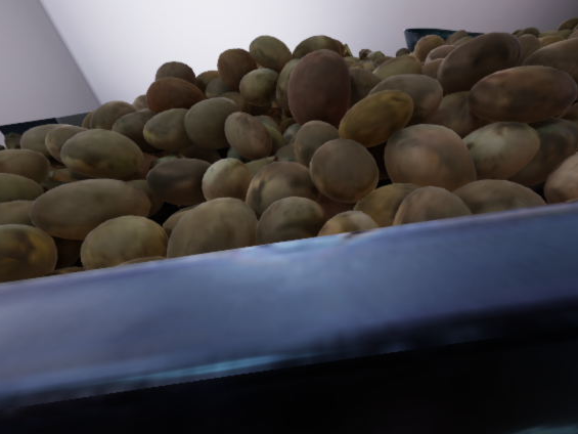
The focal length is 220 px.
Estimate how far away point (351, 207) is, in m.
0.137
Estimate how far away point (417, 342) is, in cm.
3.3
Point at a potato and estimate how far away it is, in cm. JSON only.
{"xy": [310, 87], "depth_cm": 14.1}
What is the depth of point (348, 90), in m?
0.154
